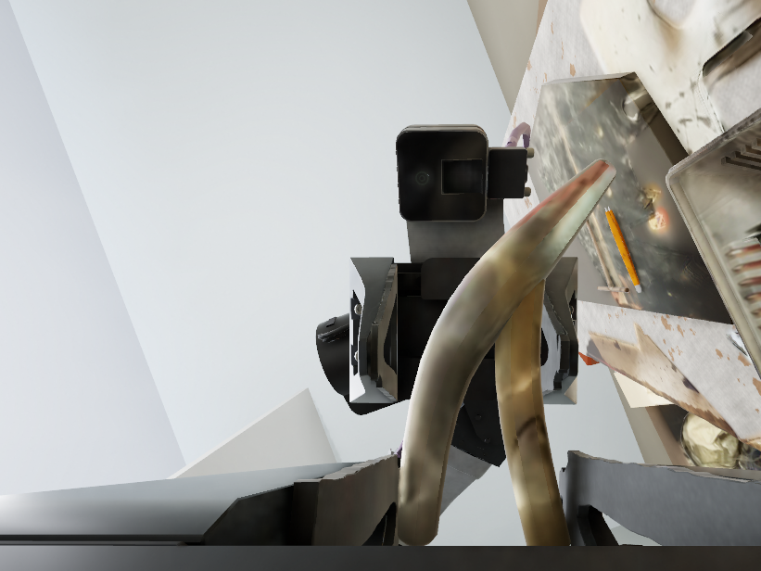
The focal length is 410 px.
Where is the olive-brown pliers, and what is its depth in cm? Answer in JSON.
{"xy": [506, 308], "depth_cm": 8.5}
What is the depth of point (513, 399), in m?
0.087
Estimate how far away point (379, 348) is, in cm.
12.7
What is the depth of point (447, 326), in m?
0.087
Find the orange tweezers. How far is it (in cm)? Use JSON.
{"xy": [628, 264], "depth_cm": 45.9}
